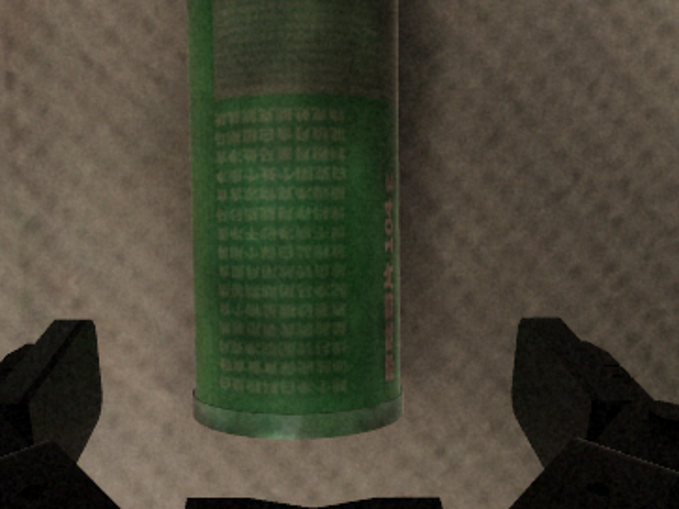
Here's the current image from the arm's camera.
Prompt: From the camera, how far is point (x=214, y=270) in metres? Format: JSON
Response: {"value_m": 0.200}

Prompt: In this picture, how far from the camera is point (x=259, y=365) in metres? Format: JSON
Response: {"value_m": 0.194}

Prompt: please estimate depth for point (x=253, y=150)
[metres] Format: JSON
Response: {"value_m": 0.192}

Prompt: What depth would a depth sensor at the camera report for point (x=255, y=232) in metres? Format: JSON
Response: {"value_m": 0.193}

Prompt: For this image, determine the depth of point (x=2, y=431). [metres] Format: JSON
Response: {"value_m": 0.096}

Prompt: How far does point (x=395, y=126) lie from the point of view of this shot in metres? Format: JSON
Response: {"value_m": 0.213}

